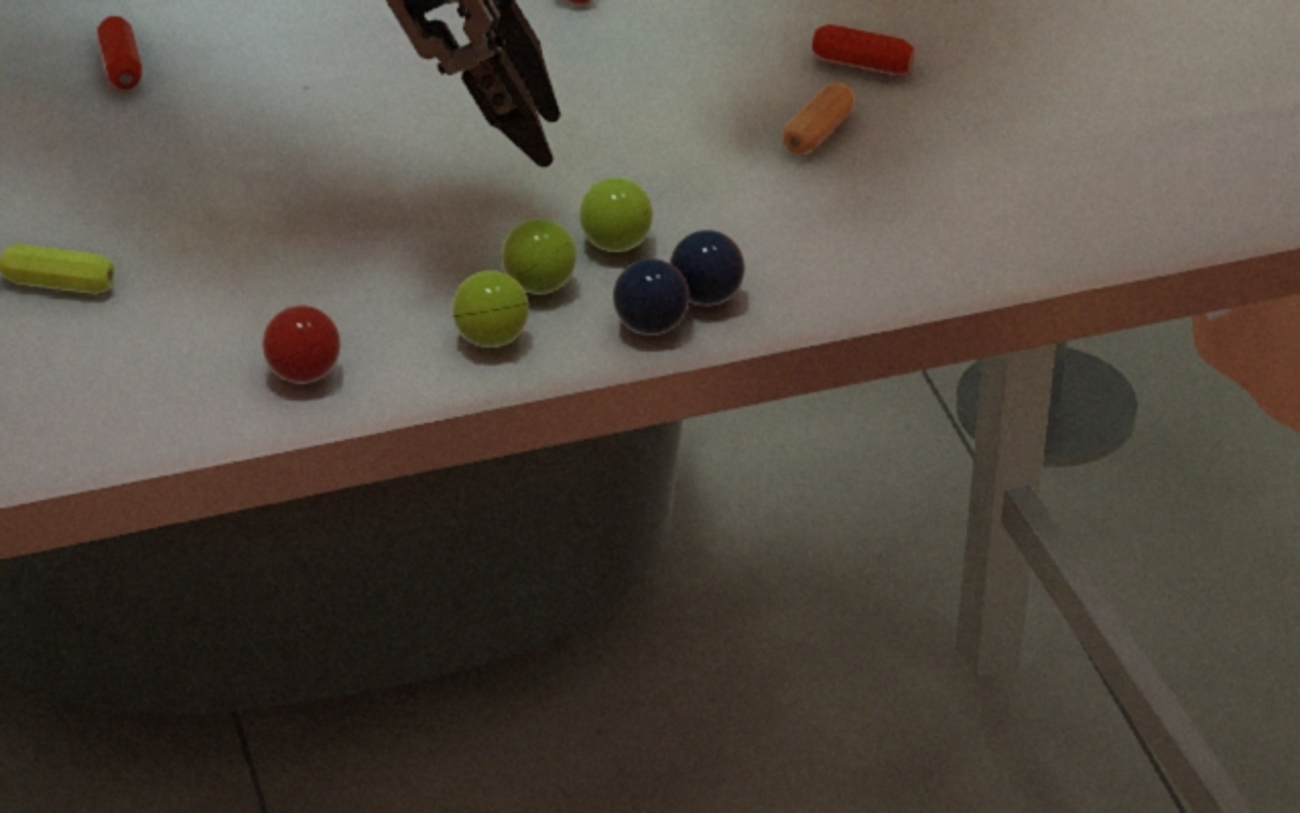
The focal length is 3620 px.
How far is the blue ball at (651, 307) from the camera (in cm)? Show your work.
Real span ≈ 3.4 cm
Edges: (651, 258), (651, 335)
Apparent span = 335 − 258 = 77 px
Distance = focal length × real span ÷ apparent span = 3620 × 3.4 ÷ 77 = 159.8 cm
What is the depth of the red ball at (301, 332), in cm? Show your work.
Real span ≈ 3.5 cm
Edges: (301, 304), (301, 384)
Apparent span = 384 − 304 = 80 px
Distance = focal length × real span ÷ apparent span = 3620 × 3.5 ÷ 80 = 158.4 cm
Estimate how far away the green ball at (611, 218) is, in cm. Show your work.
Real span ≈ 3.4 cm
Edges: (589, 241), (641, 189)
Apparent span = √((641 − 589)² + (241 − 189)²) = 74 px
Distance = focal length × real span ÷ apparent span = 3620 × 3.4 ÷ 74 = 166.3 cm
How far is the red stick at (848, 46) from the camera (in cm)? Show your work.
Real span ≈ 5.2 cm
Edges: (812, 39), (913, 59)
Apparent span = √((913 − 812)² + (59 − 39)²) = 103 px
Distance = focal length × real span ÷ apparent span = 3620 × 5.2 ÷ 103 = 182.8 cm
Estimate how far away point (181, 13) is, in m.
1.851
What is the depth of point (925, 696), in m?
2.551
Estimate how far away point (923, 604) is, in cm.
262.9
